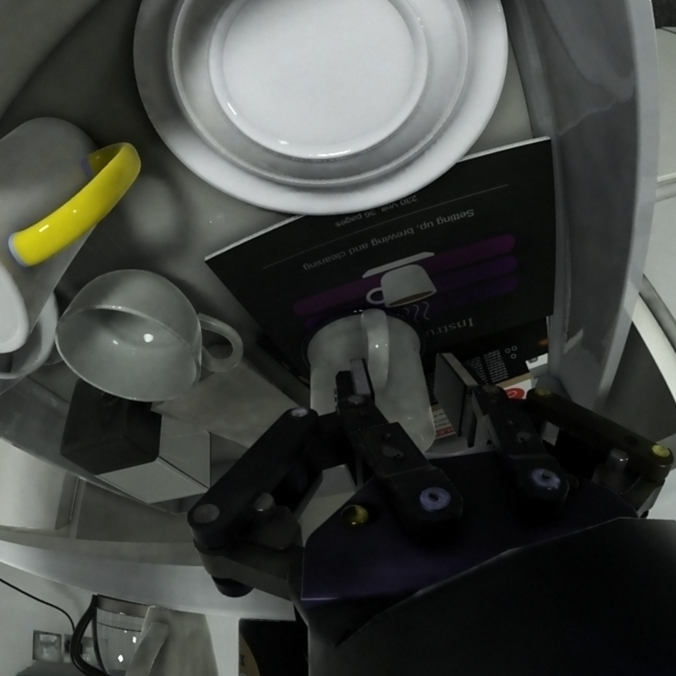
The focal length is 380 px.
[request] Does the white teacup seen at [113, 320] fall at a range of less than 10 centimetres from the camera?
A: No B: Yes
[reply] A: No
[request] Does the point at [575, 212] fall at a range of less than 10 centimetres from the camera?
A: Yes B: No
[reply] B: No
[request] Does the plain white mug seen at [172, 647] fall at a range of less than 8 centimetres from the camera?
A: No B: Yes
[reply] A: No
